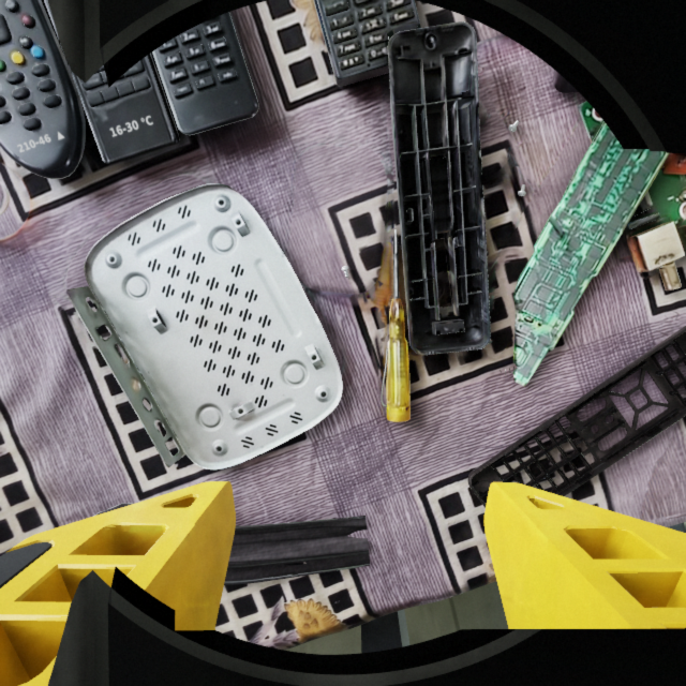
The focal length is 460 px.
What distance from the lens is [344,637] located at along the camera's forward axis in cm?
110.7

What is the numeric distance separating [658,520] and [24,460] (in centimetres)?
43.5

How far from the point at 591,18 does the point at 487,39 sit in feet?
1.088

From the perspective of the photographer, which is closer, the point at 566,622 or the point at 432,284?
the point at 566,622

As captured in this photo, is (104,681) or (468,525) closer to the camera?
(104,681)

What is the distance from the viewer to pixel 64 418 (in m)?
0.310

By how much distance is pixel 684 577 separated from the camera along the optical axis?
65 millimetres

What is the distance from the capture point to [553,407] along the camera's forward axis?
31.0 centimetres

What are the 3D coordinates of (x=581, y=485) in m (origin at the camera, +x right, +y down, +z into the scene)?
(0.159, 0.095, 0.306)

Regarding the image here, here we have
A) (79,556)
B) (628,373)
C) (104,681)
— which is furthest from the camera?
(628,373)

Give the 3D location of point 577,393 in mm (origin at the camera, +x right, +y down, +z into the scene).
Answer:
(157, 34, 308)

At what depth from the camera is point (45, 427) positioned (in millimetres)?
310

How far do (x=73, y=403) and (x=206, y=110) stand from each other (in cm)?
20.7

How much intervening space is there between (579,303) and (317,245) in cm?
17.5

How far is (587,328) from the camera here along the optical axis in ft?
0.989

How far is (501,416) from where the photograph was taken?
308 millimetres

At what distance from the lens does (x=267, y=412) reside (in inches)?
12.00

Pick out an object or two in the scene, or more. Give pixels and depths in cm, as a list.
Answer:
- yellow screwdriver (398, 403): 29.3 cm
- black open remote casing (432, 195): 27.5 cm
- vented rounded casing (210, 291): 29.6 cm
- green circuit board (611, 193): 28.0 cm
